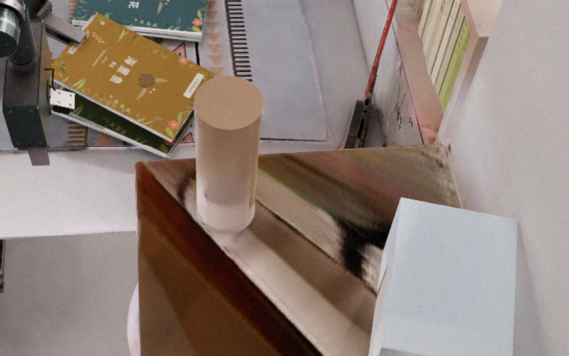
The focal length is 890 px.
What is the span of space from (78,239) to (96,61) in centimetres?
81.9

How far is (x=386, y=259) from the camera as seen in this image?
1009 millimetres

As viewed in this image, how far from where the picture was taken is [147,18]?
158.5 cm

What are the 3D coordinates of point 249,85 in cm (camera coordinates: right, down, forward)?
(-3.7, -9.8, 94.4)

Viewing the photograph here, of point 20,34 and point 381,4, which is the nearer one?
point 20,34

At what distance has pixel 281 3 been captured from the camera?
1.656 metres

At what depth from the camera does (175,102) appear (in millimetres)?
1441

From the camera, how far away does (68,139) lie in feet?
4.735

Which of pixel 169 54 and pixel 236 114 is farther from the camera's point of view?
pixel 169 54

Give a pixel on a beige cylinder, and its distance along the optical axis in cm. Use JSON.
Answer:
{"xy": [225, 141], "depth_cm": 92.7}

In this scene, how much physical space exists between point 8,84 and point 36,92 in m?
0.037

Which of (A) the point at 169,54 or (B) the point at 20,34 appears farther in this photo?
(A) the point at 169,54

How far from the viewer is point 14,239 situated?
7.056 feet

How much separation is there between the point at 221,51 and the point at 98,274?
778 millimetres

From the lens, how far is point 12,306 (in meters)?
2.051

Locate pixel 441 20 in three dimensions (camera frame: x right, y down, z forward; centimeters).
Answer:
(22.0, -22.0, 124.0)

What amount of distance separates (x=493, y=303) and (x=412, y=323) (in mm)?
90

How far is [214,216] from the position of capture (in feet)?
3.459
